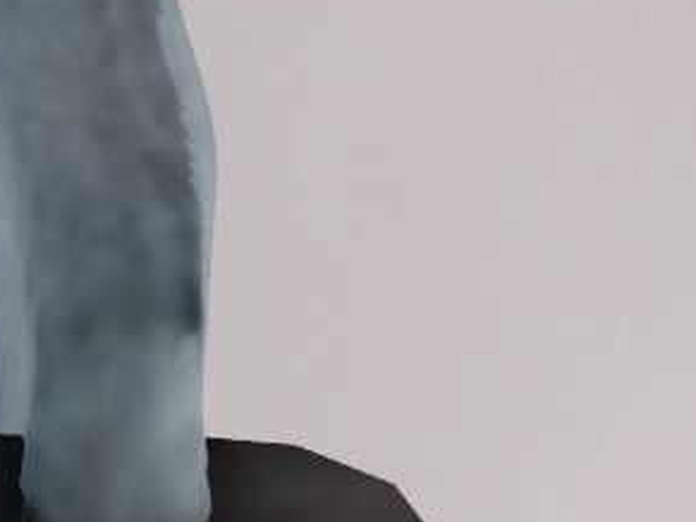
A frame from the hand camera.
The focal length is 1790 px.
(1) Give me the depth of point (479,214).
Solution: Approx. 277 mm
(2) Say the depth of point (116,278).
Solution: Approx. 87 mm
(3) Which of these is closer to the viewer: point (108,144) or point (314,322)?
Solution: Point (108,144)
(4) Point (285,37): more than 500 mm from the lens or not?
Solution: No
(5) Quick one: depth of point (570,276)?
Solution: Approx. 308 mm
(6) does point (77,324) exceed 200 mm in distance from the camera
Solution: No
